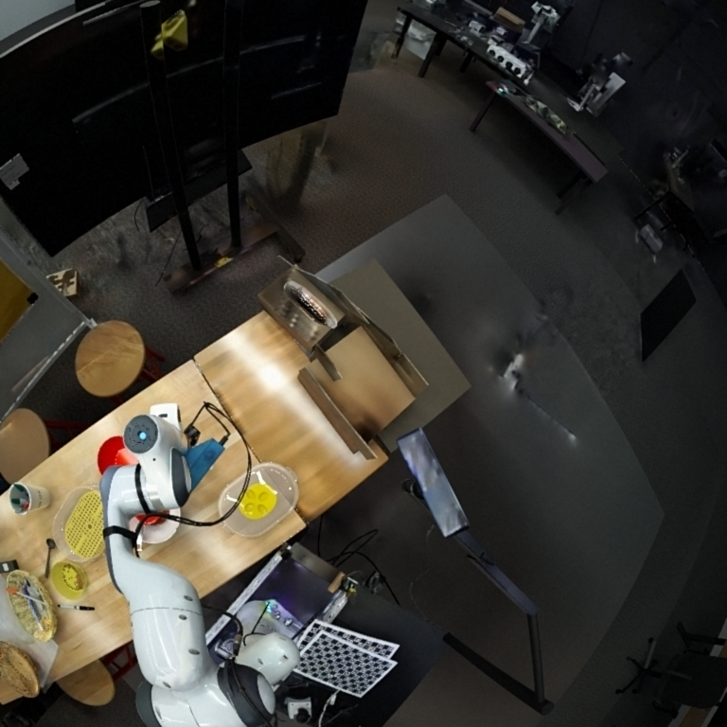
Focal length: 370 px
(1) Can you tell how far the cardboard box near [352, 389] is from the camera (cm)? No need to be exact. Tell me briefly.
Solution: 103 centimetres from the camera.
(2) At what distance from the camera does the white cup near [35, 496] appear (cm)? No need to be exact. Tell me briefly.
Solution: I'd say 68 centimetres.
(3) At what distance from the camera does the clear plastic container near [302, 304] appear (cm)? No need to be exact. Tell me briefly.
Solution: 99 centimetres, roughly.
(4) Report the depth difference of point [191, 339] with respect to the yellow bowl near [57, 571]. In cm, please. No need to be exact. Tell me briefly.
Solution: by 125 centimetres
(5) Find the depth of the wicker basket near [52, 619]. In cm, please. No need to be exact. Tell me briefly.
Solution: 60 centimetres from the camera.
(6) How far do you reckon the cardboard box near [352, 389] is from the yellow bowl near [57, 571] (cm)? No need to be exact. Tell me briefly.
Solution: Somewhere around 108 centimetres.
